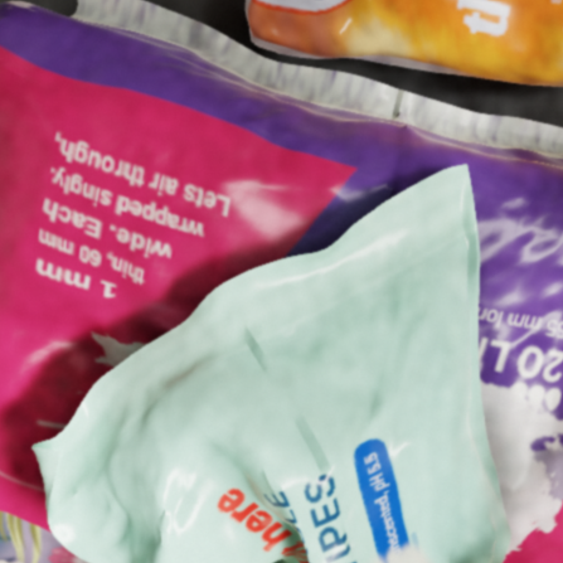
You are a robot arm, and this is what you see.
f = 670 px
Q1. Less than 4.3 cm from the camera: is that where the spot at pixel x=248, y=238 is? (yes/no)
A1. no

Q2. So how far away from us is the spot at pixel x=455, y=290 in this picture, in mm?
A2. around 97 mm

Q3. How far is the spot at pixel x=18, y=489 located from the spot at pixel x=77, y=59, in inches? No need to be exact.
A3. around 3 in

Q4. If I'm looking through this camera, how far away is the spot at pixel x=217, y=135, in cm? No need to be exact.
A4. around 10 cm

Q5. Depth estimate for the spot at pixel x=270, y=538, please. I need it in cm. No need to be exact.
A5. around 9 cm

